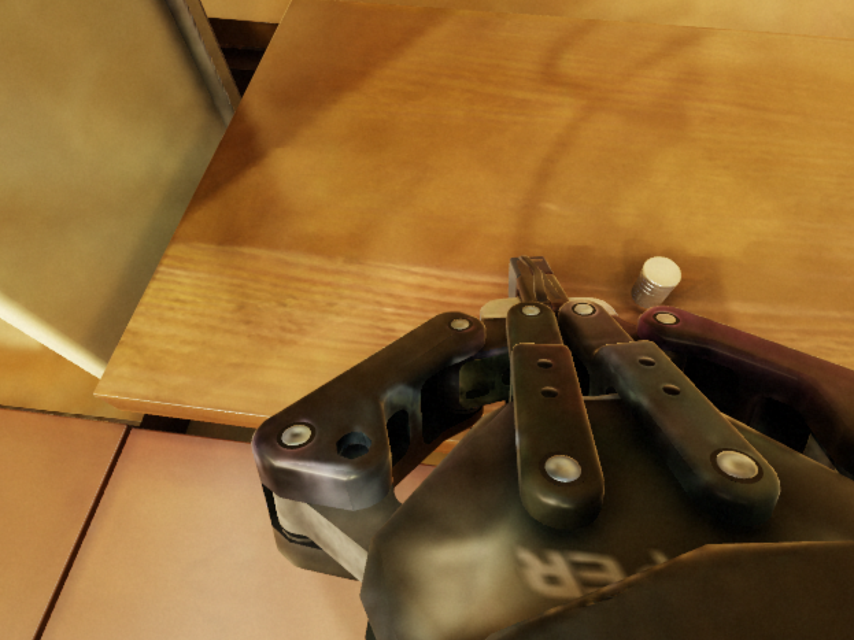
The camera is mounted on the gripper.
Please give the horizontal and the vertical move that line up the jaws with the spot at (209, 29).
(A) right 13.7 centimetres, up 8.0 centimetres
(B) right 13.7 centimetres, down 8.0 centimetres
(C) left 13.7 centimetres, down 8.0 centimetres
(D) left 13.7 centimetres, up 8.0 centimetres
D

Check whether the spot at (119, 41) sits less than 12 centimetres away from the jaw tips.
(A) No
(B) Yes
A

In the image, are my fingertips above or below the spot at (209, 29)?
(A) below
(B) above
A

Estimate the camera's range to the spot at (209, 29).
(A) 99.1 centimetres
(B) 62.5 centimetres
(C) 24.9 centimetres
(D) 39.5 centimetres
C

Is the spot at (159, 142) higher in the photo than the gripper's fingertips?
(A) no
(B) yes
B

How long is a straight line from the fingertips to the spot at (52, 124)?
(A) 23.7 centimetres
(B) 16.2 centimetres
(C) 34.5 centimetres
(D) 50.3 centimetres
B

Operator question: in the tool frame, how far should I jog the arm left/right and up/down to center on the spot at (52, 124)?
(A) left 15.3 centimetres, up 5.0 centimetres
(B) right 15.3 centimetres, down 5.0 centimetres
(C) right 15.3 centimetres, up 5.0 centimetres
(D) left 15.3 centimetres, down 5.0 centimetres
A

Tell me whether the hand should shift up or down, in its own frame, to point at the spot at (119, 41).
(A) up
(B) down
A

